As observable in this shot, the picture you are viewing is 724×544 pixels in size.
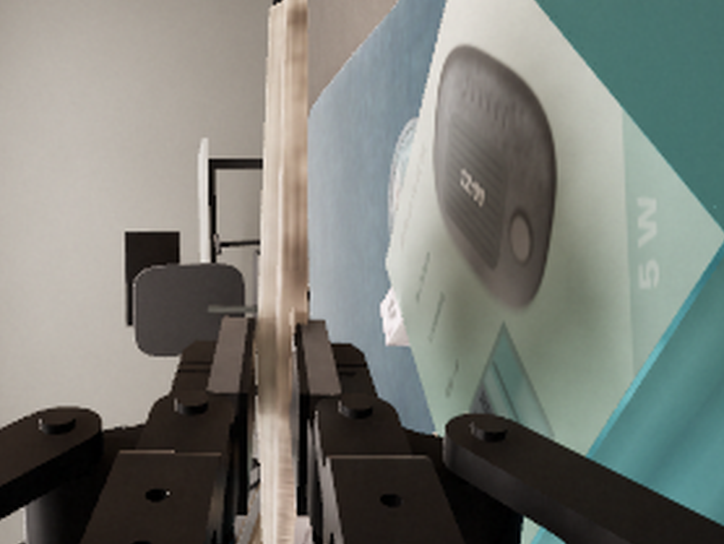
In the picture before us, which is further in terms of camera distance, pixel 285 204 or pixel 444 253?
pixel 444 253

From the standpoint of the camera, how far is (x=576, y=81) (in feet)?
0.65

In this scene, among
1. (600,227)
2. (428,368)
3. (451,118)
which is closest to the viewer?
(600,227)

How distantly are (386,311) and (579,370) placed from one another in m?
0.42

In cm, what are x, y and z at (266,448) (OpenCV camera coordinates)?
(-2.2, 4.0, 17.5)

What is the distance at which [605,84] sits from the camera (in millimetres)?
186

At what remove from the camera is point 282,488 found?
0.19 meters

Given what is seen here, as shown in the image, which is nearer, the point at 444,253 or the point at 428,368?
the point at 444,253

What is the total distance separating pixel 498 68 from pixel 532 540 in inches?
5.49

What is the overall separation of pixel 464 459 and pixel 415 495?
0.88 inches

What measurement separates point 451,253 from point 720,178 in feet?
0.42

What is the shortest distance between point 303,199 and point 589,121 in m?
0.08

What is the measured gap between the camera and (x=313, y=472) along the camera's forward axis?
0.12 metres

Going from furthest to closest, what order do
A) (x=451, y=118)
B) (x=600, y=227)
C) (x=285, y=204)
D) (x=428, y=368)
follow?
(x=428, y=368) > (x=451, y=118) > (x=600, y=227) > (x=285, y=204)

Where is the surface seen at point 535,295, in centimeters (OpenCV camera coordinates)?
(4.7, 0.6, 22.2)

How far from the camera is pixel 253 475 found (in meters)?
0.63

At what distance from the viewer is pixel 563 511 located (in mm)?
95

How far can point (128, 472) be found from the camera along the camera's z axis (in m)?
0.09

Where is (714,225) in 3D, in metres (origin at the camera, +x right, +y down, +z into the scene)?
(0.065, -0.009, 0.152)

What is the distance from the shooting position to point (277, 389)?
15.3cm

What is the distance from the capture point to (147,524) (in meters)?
0.08

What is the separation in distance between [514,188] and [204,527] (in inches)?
6.86
